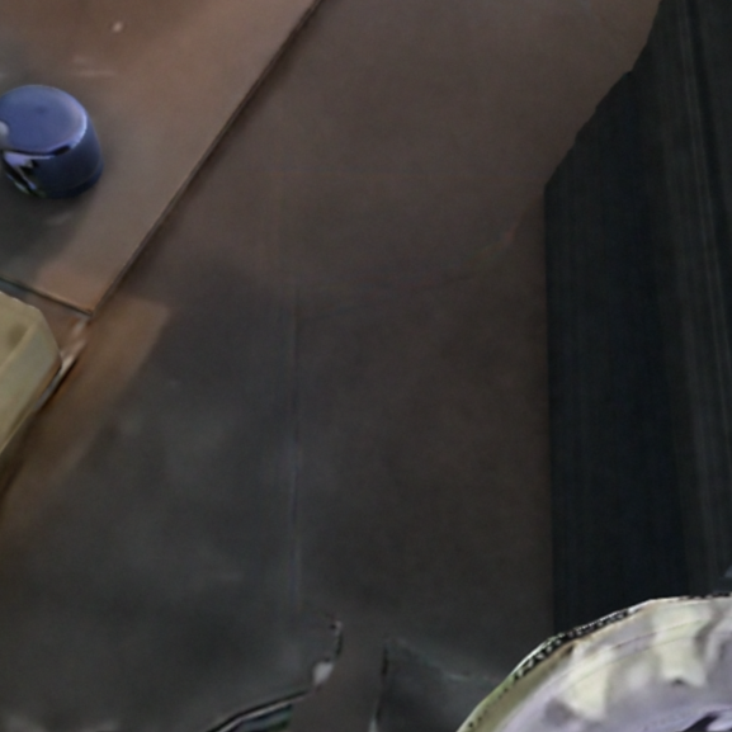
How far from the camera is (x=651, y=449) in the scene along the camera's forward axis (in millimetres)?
286

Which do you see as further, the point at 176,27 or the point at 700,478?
the point at 176,27

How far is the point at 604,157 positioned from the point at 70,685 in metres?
0.222

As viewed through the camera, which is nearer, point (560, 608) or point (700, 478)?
point (700, 478)

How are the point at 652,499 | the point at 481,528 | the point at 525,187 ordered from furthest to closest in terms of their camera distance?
the point at 525,187
the point at 481,528
the point at 652,499

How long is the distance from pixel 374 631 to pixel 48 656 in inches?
3.72

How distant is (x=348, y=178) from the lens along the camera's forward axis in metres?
0.405

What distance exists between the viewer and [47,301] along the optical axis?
1.246ft

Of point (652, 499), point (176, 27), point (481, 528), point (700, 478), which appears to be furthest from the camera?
point (176, 27)

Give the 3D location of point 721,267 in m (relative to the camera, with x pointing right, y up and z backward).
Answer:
(0.076, 0.021, -0.239)

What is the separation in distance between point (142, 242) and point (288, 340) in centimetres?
6.3

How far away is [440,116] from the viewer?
419 mm

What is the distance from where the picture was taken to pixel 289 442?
35.5cm

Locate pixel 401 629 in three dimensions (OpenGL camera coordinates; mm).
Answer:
(10, -77, -326)

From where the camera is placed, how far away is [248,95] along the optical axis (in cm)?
41.9

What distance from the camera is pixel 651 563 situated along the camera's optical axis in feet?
0.900

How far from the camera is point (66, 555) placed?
1.105 feet

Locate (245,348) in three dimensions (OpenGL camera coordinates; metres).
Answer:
(-0.040, 0.006, -0.371)

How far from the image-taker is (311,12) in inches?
17.48

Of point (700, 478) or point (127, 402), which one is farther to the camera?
point (127, 402)

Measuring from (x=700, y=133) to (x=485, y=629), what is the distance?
0.153m

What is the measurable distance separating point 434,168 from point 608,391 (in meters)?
0.131

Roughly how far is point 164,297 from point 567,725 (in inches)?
9.66
